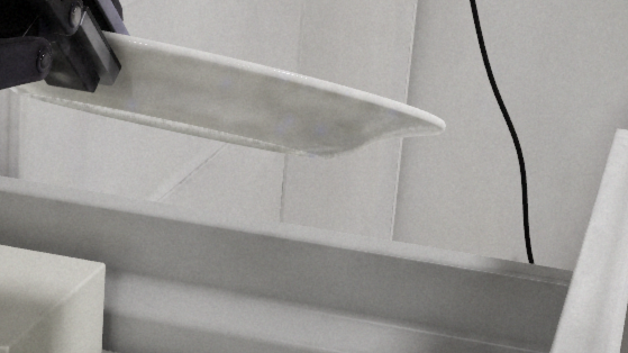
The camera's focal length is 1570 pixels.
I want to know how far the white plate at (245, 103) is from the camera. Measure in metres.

0.49 metres

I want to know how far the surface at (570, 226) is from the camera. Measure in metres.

2.04 metres

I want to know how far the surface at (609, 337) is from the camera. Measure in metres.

0.49 metres

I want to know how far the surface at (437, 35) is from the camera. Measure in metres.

2.01 metres

